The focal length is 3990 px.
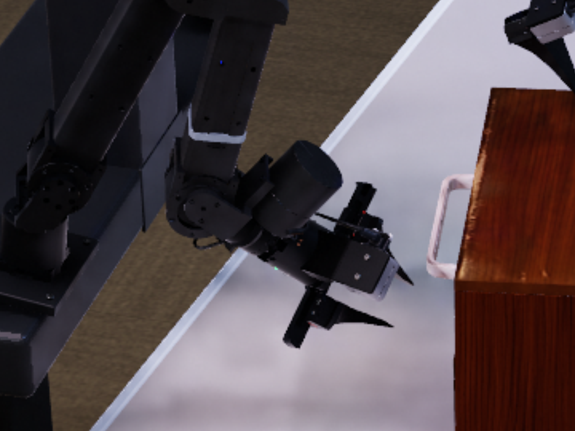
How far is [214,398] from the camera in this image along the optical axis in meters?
3.90

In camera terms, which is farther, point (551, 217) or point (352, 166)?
point (352, 166)

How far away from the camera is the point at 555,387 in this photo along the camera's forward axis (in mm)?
3722

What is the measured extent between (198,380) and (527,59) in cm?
70.7

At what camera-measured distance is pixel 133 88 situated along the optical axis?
3.63 m

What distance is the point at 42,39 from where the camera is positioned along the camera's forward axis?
416.7cm

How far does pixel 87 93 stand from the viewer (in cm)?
363.2

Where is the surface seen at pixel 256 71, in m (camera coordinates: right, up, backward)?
(-0.028, 0.131, -3.620)

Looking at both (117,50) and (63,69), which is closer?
(117,50)

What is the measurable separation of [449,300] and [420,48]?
516 millimetres

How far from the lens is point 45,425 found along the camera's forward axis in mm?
4348

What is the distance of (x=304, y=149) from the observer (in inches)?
146.06

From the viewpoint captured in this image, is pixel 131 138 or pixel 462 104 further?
pixel 462 104

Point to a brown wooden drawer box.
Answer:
(561,217)

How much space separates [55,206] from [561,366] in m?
0.49

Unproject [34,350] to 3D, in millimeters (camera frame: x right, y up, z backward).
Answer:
(-235, -125, -3715)

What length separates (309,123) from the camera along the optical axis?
5.78 metres

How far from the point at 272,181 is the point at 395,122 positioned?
64.7 cm
